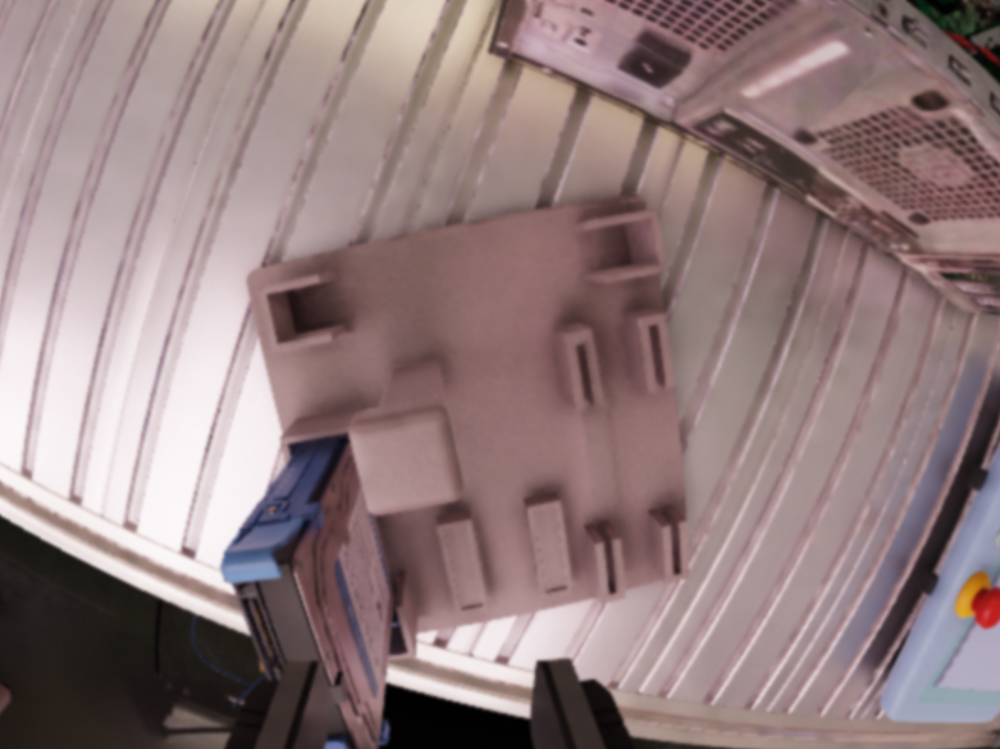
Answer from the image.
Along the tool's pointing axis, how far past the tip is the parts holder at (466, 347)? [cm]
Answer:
20.1 cm
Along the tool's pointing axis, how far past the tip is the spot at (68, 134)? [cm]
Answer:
20.7 cm
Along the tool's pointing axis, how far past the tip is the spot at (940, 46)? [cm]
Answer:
3.3 cm
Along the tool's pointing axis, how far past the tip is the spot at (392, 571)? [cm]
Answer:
20.2 cm
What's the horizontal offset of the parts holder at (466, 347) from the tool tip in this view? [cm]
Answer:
1.9 cm to the right
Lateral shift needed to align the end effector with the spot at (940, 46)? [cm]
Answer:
15.8 cm to the right
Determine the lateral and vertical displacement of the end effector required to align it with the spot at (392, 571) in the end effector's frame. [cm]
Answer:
2.0 cm to the left; 7.5 cm down
